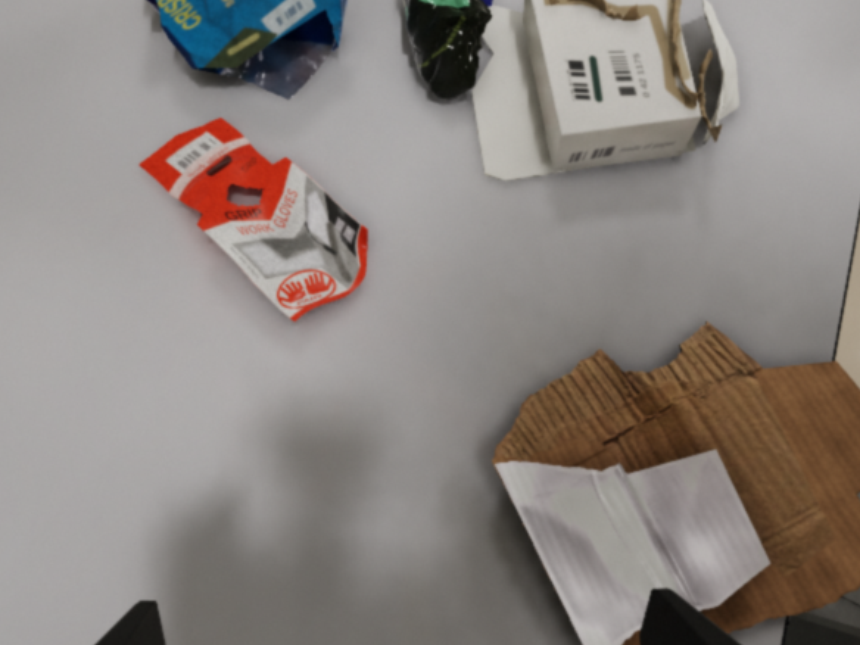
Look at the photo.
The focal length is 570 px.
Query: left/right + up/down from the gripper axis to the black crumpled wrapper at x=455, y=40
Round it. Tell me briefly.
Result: 0.04 m right and 0.10 m up should do it.
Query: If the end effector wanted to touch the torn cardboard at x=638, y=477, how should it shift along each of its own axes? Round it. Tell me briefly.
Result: You'd move 0.10 m right, 0.05 m down and 0.10 m forward.
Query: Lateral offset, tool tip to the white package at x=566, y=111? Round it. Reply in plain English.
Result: 0.08 m right to line up with the white package at x=566, y=111.
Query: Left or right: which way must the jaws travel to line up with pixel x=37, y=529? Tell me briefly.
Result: I'd say left.
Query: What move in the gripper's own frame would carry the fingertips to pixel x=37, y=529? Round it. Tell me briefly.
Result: Go 0.16 m left, 0.11 m down and 0.13 m forward.
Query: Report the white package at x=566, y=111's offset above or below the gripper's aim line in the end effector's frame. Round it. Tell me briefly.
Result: A correction of 0.07 m up.
